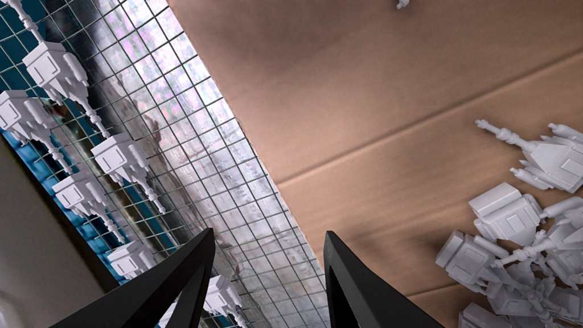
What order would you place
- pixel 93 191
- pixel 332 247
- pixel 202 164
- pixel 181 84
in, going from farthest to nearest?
pixel 202 164
pixel 181 84
pixel 93 191
pixel 332 247

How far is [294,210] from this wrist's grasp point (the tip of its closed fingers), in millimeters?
69

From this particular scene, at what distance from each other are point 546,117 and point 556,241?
68 millimetres

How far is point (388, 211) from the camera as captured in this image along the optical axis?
0.570 ft

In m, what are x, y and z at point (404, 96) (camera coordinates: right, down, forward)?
(0.066, -0.040, 0.149)

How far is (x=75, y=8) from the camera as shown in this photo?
215 mm

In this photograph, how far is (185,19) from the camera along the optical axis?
15.4 cm

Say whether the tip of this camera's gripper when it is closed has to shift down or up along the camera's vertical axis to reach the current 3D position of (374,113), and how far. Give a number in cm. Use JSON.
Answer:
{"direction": "up", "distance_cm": 6.5}

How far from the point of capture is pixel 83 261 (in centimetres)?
24.4

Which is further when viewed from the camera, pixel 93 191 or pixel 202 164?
pixel 202 164

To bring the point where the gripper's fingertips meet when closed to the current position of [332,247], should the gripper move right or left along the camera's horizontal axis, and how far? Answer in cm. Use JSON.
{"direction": "right", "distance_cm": 2.6}

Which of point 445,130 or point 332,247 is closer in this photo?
point 332,247

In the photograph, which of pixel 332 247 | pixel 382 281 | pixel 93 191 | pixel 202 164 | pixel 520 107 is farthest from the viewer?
pixel 202 164

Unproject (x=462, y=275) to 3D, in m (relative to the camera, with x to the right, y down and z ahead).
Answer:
(0.106, 0.069, 0.157)

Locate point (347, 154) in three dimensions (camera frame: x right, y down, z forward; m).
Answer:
(0.036, -0.007, 0.165)

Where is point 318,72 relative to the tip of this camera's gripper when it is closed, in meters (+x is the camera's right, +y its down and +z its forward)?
(0.026, -0.090, 0.035)

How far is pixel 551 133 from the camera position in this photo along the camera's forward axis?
14.3 centimetres

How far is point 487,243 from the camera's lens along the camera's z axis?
0.154 meters

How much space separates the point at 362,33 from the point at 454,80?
58mm

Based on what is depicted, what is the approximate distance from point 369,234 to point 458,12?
0.142 meters

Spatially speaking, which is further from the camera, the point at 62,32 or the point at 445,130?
the point at 62,32

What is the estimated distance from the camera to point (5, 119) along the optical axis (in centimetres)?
18.1

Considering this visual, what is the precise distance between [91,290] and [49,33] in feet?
0.785

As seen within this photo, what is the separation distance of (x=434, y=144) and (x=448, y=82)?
36mm

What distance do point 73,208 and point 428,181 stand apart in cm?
26.7

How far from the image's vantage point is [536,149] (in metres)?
0.134

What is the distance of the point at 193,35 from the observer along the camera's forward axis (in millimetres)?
156
